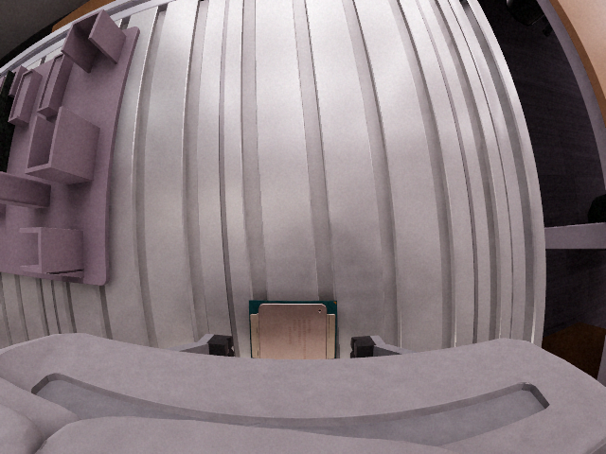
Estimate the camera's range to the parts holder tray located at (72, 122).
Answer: Roughly 13.5cm
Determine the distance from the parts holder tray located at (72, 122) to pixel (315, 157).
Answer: Roughly 16.7cm
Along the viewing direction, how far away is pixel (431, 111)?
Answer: Roughly 17.4cm
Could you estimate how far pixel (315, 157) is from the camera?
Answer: Roughly 17.8cm
